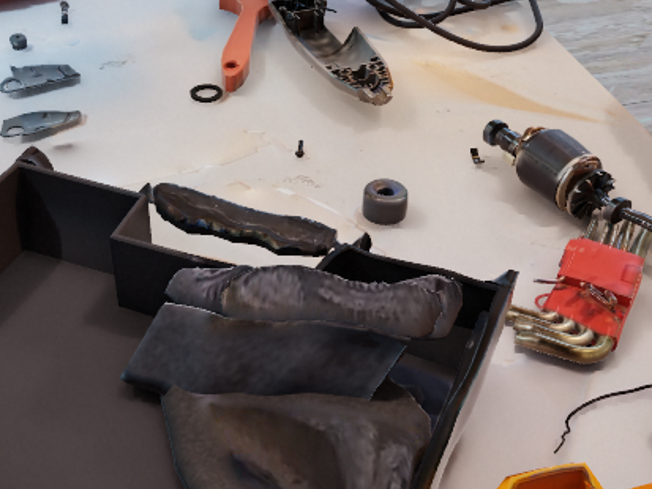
Calculate the distance from the grey power tool housing at [357, 71] to the grey cloth at [359, 336].
[A] 173.2 cm
[B] 96.5 cm
[C] 29.9 cm
[D] 53.7 cm
C

Please compare the grey power tool housing at [357, 71] and the dark grey cylinder at [384, 191] and say which is nearer to the camera.
[A] the grey power tool housing
[B] the dark grey cylinder
B

From the camera's viewpoint, is the motor armature at [540, 166] closer in than the grey cloth at [359, 336]?
[A] Yes
[B] No
B

Would you say the surface at [376, 278] sits under 20 cm away from the camera?
[A] No
[B] Yes
A

What's the depth of the surface at [155, 362] in this frame?
[A] 76.8 cm
[B] 49.7 cm
B

Of the surface at [267, 453] and the surface at [68, 196], which sits deeper in the scene?
[A] the surface at [68, 196]
[B] the surface at [267, 453]
A

Please determine how far apart the motor armature at [540, 166] and the surface at [155, 362] are.
[A] 26.1 cm
[B] 107.4 cm
[C] 12.9 cm
[D] 53.0 cm
A

Depth reading at the surface at [272, 412]?
[A] 4.8 cm
[B] 47.8 cm
[C] 22.3 cm
[D] 10.4 cm
B

